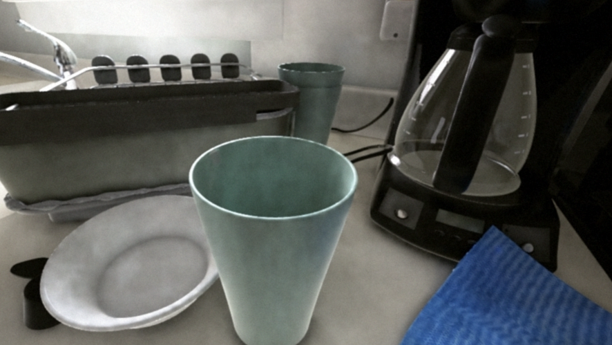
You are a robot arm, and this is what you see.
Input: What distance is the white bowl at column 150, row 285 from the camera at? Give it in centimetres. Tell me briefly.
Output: The white bowl at column 150, row 285 sits about 21.0 centimeters away.
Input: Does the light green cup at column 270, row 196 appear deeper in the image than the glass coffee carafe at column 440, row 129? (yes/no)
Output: no
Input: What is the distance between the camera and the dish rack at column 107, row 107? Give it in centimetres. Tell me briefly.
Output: Roughly 20.8 centimeters.
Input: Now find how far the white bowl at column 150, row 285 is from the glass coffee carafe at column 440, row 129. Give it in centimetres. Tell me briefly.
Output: Close to 30.2 centimeters.
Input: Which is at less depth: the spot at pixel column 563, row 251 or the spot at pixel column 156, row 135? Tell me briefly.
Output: That's the spot at pixel column 156, row 135.
